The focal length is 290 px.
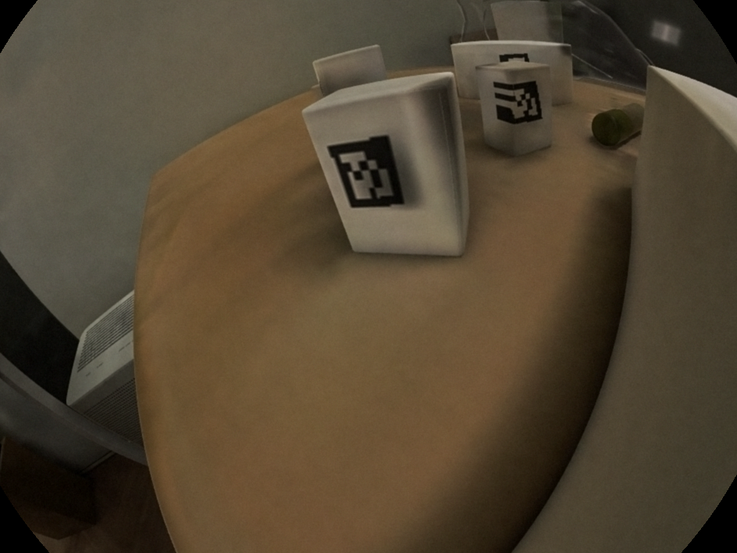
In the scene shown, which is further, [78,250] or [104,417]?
[78,250]

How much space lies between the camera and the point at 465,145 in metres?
0.143

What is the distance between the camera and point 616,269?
0.213 feet

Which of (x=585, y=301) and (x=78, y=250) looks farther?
(x=78, y=250)

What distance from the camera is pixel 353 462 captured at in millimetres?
52

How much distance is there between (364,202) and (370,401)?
0.053m

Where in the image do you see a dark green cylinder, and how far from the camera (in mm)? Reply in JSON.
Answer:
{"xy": [603, 125], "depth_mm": 108}

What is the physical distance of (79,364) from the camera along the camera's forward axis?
1.253 feet

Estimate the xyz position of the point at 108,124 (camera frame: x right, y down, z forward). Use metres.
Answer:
(-0.541, -0.312, 0.375)

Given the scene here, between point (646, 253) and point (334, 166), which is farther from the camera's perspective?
point (334, 166)

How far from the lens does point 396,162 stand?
70 millimetres

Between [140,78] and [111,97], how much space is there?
0.073m

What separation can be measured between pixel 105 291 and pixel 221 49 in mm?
638

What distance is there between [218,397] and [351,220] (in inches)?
2.60

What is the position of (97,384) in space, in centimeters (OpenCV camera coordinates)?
(-47.5, 19.5, 33.1)

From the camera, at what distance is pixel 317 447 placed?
5.6 centimetres

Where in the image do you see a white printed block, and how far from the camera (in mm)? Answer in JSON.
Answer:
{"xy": [415, 169], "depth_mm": 69}

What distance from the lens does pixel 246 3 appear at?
0.398 metres

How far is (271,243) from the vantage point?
11.9 cm
